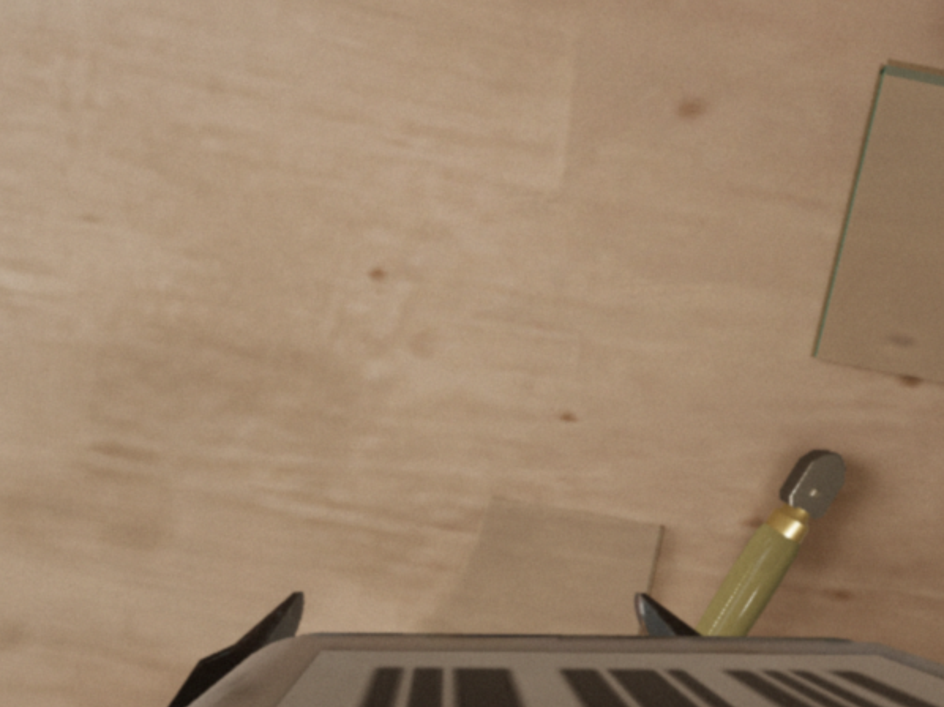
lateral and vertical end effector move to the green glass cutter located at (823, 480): 13.8 cm right and 1.9 cm up
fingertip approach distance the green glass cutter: 3.0 cm
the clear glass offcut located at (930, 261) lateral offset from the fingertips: 18.2 cm right
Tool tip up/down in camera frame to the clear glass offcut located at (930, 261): up
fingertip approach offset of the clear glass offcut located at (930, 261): 4.1 cm
